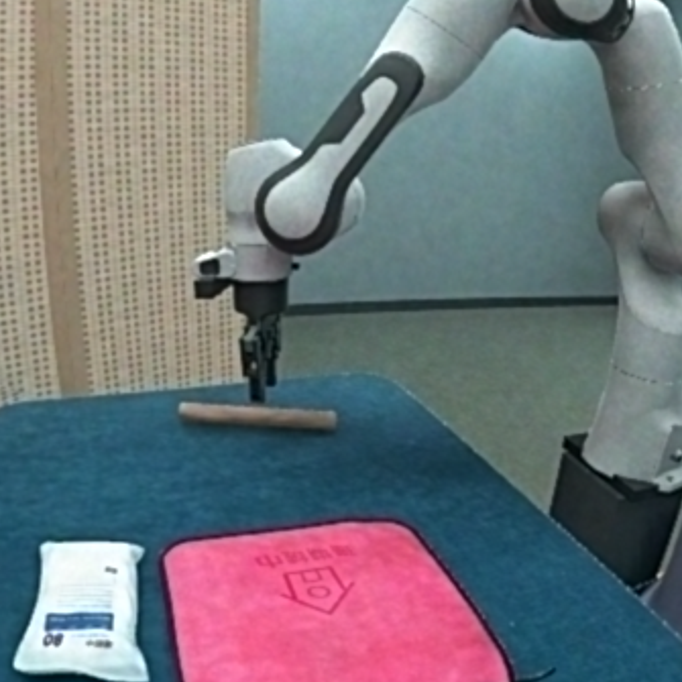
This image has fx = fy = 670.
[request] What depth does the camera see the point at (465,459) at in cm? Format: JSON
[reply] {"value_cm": 90.7}
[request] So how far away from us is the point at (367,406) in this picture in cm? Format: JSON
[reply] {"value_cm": 106.9}
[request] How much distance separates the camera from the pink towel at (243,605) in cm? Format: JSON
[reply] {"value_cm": 57.9}
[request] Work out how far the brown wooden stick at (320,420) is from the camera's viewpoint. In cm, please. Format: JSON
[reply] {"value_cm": 96.3}
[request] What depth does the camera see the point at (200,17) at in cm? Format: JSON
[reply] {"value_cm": 134.2}
